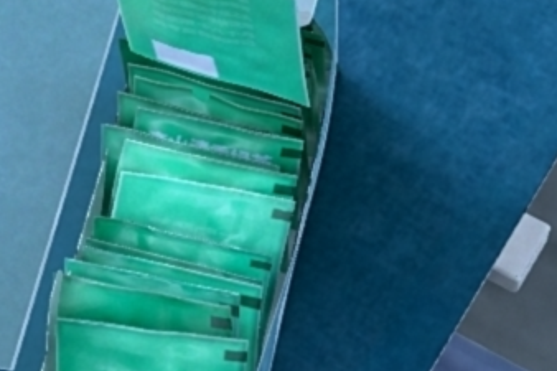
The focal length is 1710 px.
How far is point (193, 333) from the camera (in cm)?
73.7
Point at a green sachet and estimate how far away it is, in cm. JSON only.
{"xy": [211, 108], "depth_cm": 80.9}
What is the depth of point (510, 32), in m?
0.904
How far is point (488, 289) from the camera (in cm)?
162.7
